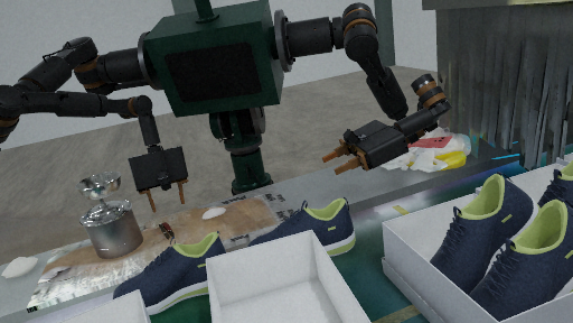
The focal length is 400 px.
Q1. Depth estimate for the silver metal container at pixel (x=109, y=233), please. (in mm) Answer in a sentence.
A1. The silver metal container at pixel (x=109, y=233) has a depth from the camera of 998 millimetres.

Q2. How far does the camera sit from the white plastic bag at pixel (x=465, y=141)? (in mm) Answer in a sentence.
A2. The white plastic bag at pixel (x=465, y=141) has a depth from the camera of 1209 millimetres.

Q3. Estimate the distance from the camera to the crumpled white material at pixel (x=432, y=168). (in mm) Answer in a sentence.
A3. The crumpled white material at pixel (x=432, y=168) lies at roughly 1180 millimetres from the camera.

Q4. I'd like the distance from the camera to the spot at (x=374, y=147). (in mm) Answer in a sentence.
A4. The spot at (x=374, y=147) sits 844 millimetres from the camera.

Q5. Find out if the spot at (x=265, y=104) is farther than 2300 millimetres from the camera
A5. No

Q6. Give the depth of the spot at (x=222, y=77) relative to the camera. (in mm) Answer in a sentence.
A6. In this image, the depth of the spot at (x=222, y=77) is roughly 1091 millimetres.

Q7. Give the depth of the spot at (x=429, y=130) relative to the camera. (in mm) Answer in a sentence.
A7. The estimated depth of the spot at (x=429, y=130) from the camera is 1207 millimetres.

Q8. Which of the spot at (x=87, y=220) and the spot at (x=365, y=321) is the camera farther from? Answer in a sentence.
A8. Comparing the spot at (x=365, y=321) and the spot at (x=87, y=220), the more distant object is the spot at (x=87, y=220).

